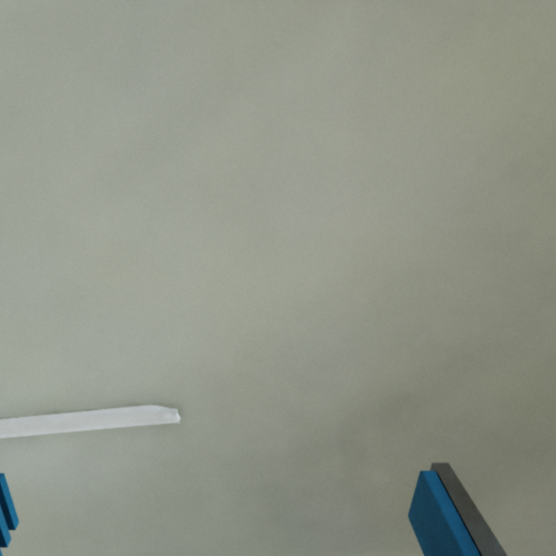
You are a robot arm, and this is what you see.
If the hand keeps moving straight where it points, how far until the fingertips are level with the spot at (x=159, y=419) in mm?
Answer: 85 mm.
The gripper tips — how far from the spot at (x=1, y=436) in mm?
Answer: 169 mm.
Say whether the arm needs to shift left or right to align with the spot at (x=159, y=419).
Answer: Left.
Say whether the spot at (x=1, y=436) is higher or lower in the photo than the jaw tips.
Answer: Higher.
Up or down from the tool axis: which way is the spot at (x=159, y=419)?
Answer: Down.
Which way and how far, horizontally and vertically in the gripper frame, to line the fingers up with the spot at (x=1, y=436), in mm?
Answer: Left by 112 mm, down by 82 mm.
